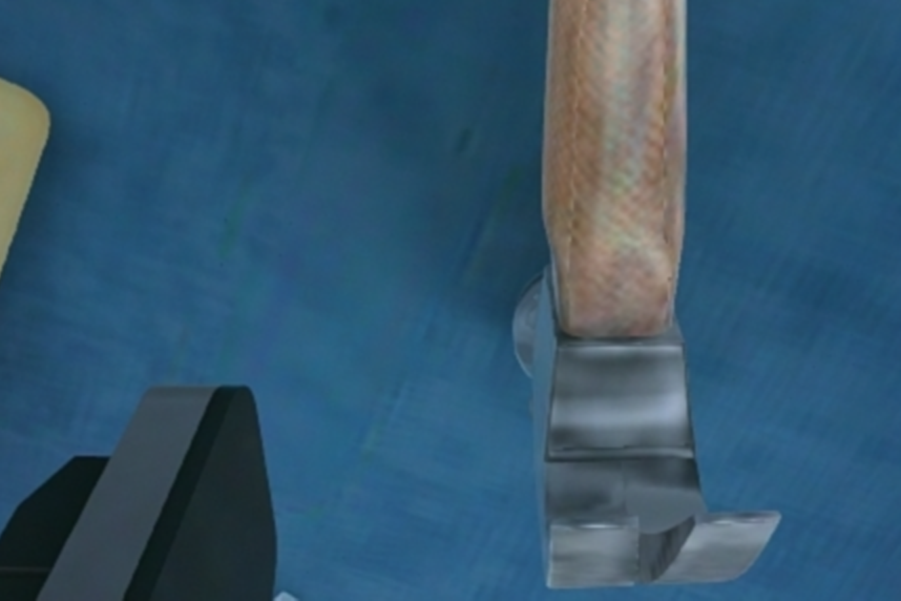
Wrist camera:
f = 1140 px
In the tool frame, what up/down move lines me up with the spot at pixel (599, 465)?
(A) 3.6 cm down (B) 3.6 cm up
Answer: (A) 3.6 cm down
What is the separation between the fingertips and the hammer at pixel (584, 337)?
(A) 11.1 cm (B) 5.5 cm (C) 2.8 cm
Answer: (B) 5.5 cm
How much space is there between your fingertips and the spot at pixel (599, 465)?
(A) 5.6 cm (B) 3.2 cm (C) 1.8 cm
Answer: (A) 5.6 cm
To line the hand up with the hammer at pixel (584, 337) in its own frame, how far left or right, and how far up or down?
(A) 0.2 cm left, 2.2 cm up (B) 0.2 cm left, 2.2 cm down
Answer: (B) 0.2 cm left, 2.2 cm down
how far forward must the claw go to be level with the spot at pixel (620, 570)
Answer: 1.8 cm
